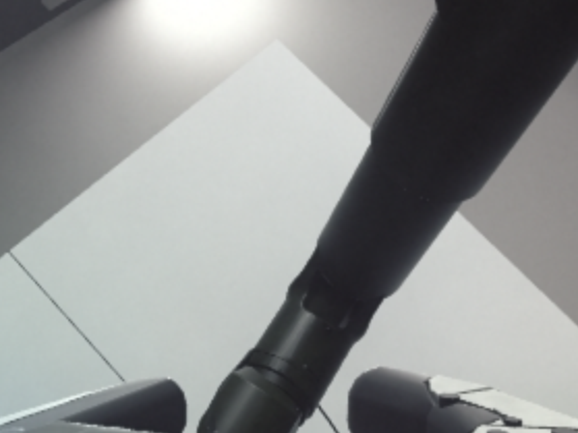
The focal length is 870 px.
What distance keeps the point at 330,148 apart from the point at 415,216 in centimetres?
40.4

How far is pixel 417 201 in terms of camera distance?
2.010 ft

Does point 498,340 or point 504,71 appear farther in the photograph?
point 498,340

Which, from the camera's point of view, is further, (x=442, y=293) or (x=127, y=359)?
(x=442, y=293)

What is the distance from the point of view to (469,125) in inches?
21.35

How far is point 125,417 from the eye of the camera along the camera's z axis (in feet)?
0.530

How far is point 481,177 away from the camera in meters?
0.590

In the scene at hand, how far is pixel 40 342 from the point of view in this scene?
2.996ft

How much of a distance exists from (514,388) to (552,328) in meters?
0.082

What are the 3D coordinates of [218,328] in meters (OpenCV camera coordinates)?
(-0.076, 0.119, 0.942)

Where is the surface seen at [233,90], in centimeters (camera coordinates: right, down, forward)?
(-6.6, -15.0, 102.4)

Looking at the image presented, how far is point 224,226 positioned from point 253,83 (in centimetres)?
18.1

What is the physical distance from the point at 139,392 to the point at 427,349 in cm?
82.4

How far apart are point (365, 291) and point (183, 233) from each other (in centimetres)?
31.7

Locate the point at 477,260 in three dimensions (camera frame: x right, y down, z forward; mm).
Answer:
(213, 48, 1003)

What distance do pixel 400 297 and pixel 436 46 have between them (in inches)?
19.29

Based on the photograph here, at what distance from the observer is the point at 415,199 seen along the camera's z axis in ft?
2.007

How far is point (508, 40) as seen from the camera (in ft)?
1.604

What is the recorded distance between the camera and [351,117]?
1034 millimetres

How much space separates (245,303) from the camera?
3.129ft

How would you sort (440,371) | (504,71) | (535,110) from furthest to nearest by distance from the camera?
(440,371) > (535,110) > (504,71)

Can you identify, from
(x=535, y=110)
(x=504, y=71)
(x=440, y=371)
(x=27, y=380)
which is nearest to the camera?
(x=504, y=71)
